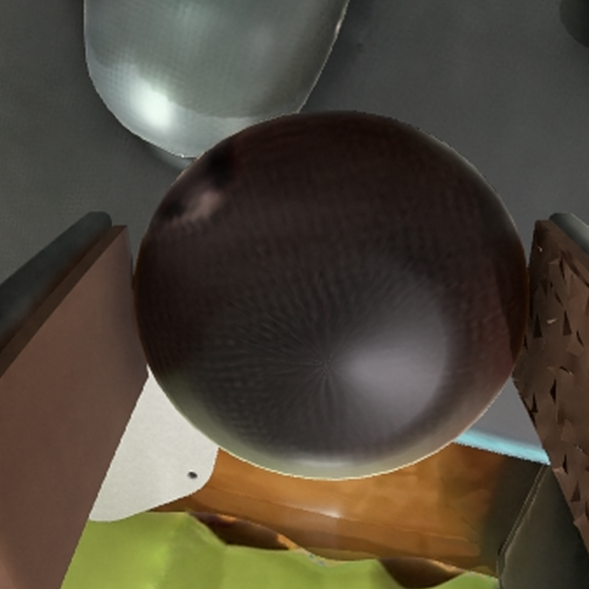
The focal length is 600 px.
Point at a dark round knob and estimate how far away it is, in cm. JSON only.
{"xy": [296, 233], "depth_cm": 6.5}
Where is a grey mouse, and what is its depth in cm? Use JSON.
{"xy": [207, 62], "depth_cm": 12.3}
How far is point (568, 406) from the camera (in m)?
0.06
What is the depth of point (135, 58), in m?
0.12
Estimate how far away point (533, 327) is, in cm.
7.6
